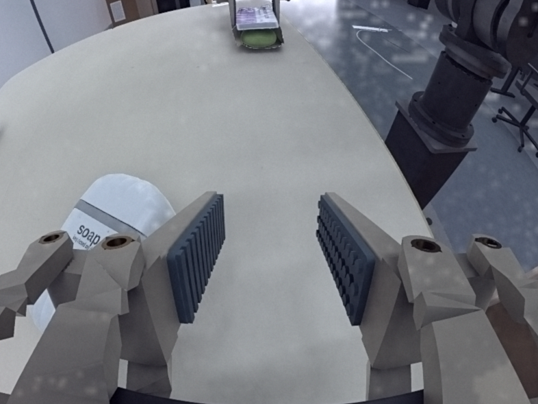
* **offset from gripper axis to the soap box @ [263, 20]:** Left by 0.9 cm, up by 19.4 cm.
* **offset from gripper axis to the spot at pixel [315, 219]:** Right by 2.9 cm, down by 2.2 cm.
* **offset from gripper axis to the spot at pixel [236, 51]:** Left by 4.6 cm, up by 15.0 cm.
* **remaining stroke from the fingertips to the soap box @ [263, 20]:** 25.3 cm.
